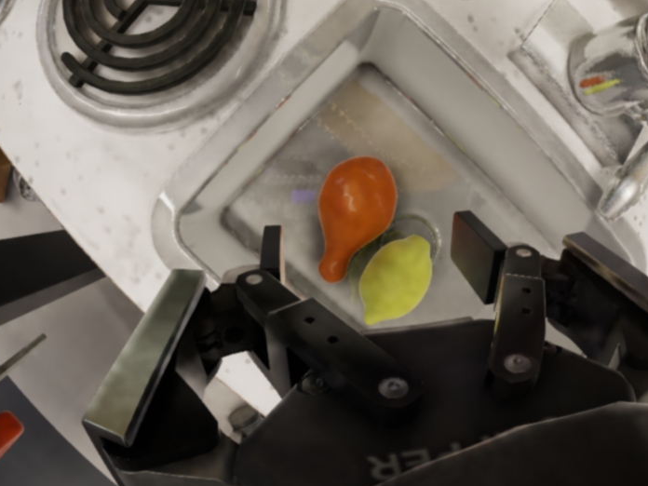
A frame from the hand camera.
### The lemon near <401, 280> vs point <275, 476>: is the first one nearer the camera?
No

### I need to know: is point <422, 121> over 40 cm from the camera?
No

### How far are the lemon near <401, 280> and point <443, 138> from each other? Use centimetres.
10.1 cm

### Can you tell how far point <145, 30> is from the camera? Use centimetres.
17.1 cm

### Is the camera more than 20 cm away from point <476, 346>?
No

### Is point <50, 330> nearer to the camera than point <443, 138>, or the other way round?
Point <443, 138>

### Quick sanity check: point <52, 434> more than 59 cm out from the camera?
Yes

